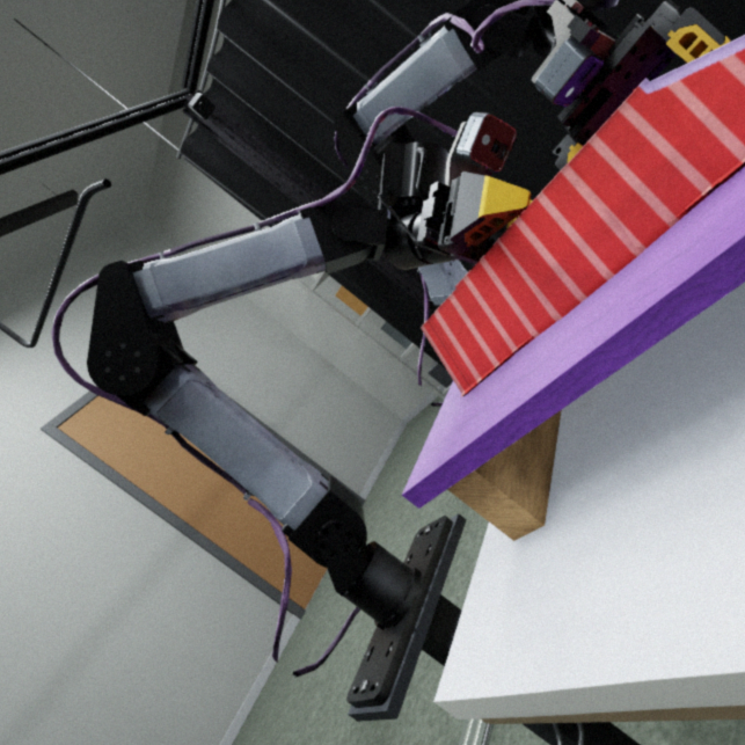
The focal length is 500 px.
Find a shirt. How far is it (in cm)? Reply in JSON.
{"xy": [716, 89], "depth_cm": 29.7}
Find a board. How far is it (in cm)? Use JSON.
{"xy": [489, 467], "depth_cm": 43.2}
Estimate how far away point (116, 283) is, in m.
0.468
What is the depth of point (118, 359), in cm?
46.6
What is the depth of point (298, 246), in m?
0.502
